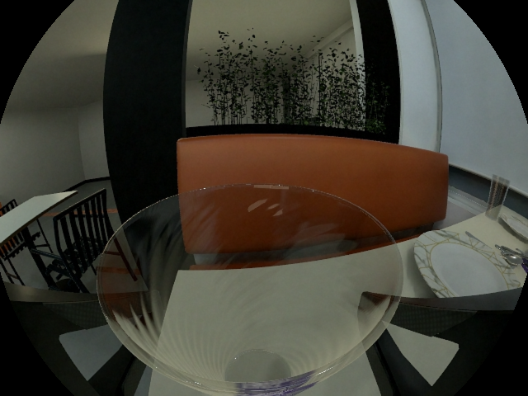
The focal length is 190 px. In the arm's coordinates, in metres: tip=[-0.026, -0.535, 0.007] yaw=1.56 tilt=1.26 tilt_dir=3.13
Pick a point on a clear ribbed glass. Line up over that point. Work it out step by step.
Clear ribbed glass: at (308, 313)
Spot straight below the gripper: (260, 373)
Offset right in the picture ≈ 0.028 m
Offset up in the picture ≈ 0.013 m
Picture right, in the arm's axes = (cos(yaw), sin(yaw)) = (cos(1.56), sin(1.56)) = (0.011, 1.000)
Picture up, in the arm's axes = (-sin(yaw), cos(yaw)) = (-1.000, 0.011)
Move = offset right × picture right + offset up × picture up = 0.028 × (0.011, 1.000) + 0.013 × (-1.000, 0.011) = (-0.013, 0.028) m
Target = tip + move = (-0.026, -0.535) + (-0.013, 0.028) = (-0.039, -0.507) m
Length of the move = √((-0.013)² + 0.028²) = 0.031 m
Lined up to begin with (within 0.02 m)? 0.031 ≥ 0.02, so no
